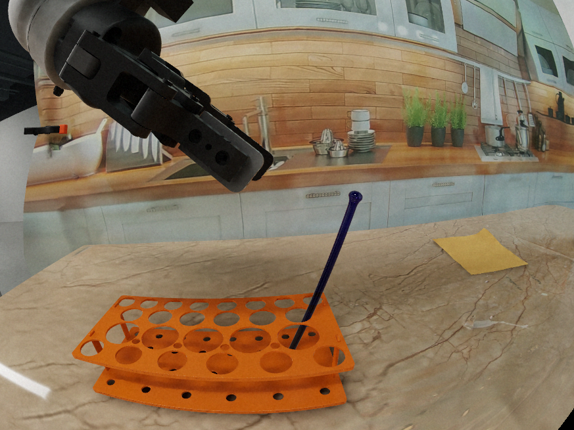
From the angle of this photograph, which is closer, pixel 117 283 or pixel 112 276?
pixel 117 283

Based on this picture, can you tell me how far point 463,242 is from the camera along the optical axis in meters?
0.436

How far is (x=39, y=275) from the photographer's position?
0.314 meters

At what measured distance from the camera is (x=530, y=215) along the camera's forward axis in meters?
0.551

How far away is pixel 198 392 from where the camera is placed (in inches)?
6.11

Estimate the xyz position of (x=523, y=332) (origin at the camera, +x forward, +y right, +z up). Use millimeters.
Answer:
(173, 262, -133)

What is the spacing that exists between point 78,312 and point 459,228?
76.5 cm

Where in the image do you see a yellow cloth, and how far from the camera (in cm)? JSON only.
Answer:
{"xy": [482, 251], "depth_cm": 38.5}

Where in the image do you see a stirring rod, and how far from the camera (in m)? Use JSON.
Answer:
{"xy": [353, 205], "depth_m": 0.169}

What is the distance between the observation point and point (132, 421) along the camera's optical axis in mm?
123

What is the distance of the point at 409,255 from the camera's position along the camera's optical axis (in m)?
0.416

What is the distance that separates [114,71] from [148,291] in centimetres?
32.9

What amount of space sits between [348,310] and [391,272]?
0.121m

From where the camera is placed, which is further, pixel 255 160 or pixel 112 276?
pixel 112 276

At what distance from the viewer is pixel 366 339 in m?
0.230

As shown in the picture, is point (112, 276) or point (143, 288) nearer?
point (143, 288)

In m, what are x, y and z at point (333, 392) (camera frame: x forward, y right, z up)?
(0.159, 0.037, -0.135)

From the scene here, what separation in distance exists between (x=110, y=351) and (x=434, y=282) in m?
0.386

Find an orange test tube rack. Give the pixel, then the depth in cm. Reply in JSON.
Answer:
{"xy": [315, 358], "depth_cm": 19.7}

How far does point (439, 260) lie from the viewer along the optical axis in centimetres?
38.3
